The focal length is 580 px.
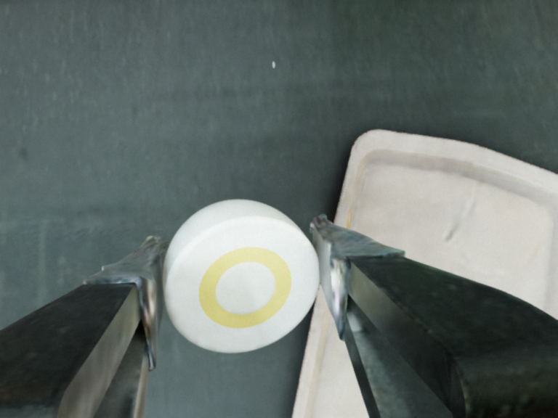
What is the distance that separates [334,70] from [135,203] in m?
0.154

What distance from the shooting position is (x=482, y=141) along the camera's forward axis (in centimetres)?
37.9

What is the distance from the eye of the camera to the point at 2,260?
33.7cm

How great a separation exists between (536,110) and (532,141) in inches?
0.89

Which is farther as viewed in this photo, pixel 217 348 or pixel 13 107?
pixel 13 107

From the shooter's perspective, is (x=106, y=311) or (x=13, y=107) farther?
(x=13, y=107)

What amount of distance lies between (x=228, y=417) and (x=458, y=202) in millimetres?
191

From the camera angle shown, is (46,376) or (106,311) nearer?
(46,376)

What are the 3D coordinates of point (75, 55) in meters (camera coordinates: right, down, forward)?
(-0.130, -0.098, 0.368)

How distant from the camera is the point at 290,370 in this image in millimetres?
337

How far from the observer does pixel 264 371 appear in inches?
13.23

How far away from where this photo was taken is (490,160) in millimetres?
362

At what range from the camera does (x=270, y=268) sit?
0.141 m

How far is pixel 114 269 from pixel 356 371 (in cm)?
5.7

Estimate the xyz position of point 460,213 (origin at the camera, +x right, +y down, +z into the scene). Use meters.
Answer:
(0.114, 0.003, 0.363)

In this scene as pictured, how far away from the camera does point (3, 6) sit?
0.371 metres

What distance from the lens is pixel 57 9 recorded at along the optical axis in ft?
1.227
